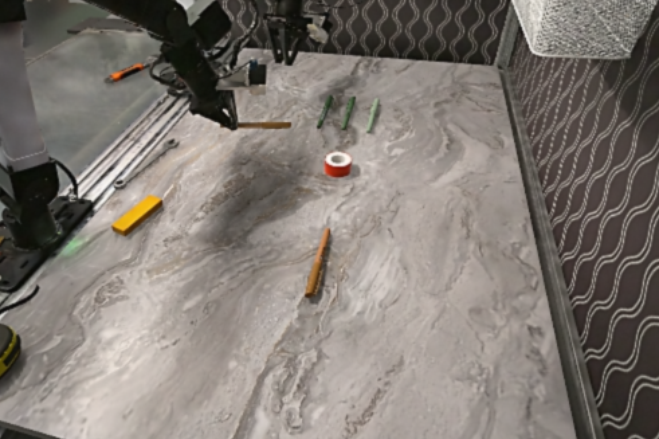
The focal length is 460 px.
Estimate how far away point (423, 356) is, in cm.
55.6
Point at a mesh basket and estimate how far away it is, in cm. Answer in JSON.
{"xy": [528, 0], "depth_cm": 57.7}
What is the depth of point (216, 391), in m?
0.530
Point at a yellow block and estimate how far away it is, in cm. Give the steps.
Location: (146, 206)
Opposite edges: (116, 232), (158, 198)
Span in pixels = sqrt((158 - 116)**2 + (232 - 198)**2) = 54 px
True span ~ 9.0 cm
Depth = focal length * true span / span in pixels = 460 * 9.0 / 54 = 76.7 cm
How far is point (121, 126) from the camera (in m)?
1.013
